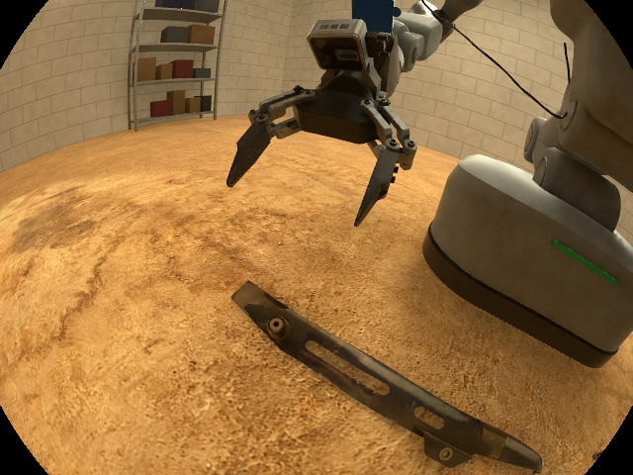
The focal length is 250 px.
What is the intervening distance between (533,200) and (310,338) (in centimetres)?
39.5

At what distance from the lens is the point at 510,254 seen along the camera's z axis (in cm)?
29.5

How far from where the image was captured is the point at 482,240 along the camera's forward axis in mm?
328

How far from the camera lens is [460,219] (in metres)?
0.365

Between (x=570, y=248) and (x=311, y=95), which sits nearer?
(x=311, y=95)

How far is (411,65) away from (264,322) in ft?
1.409

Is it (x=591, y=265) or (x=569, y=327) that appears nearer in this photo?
(x=591, y=265)

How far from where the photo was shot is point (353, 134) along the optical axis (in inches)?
7.35

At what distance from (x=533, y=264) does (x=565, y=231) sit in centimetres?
7.4

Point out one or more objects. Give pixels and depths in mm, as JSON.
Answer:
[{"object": "chain guard", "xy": [455, 439], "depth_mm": 198}]

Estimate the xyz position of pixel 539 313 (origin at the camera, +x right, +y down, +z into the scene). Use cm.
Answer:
(37.2, 12.6, 27.8)

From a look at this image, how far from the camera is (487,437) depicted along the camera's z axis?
18.5 centimetres

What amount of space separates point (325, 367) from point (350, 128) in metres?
0.283

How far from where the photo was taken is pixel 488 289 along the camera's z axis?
33.3 cm

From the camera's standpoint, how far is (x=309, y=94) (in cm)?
18.6

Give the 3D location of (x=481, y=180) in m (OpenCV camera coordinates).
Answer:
(0.266, -0.092, 0.330)

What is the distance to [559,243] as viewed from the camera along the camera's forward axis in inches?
9.28

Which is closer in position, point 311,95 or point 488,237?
point 311,95
